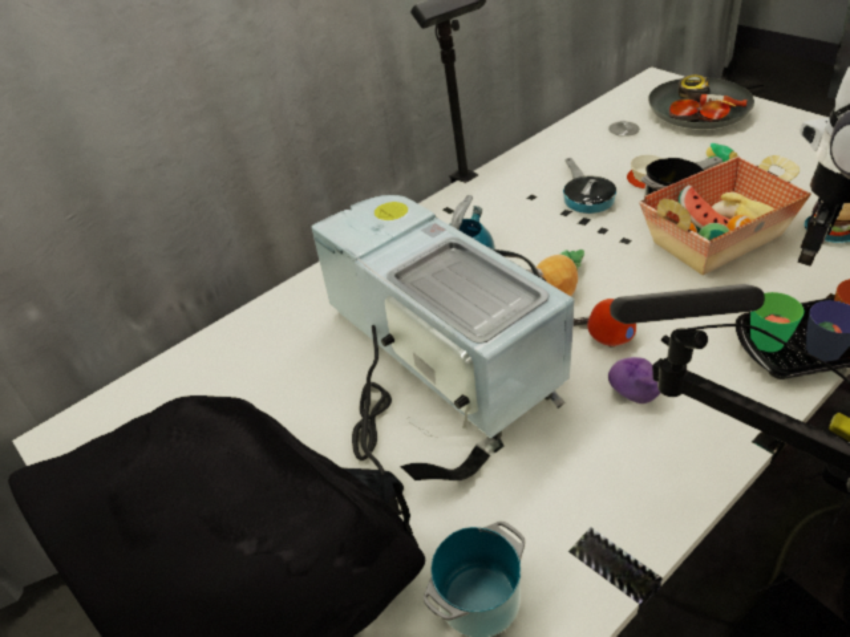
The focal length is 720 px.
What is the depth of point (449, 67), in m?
1.540
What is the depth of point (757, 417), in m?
0.811
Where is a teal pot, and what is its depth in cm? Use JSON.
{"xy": [476, 583], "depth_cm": 95.7}
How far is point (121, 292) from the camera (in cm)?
167.1
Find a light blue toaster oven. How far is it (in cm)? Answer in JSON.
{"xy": [391, 220], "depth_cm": 124.2}
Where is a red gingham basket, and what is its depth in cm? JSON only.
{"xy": [672, 215], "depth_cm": 144.8}
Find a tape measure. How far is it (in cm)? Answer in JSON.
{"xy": [697, 82], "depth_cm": 183.4}
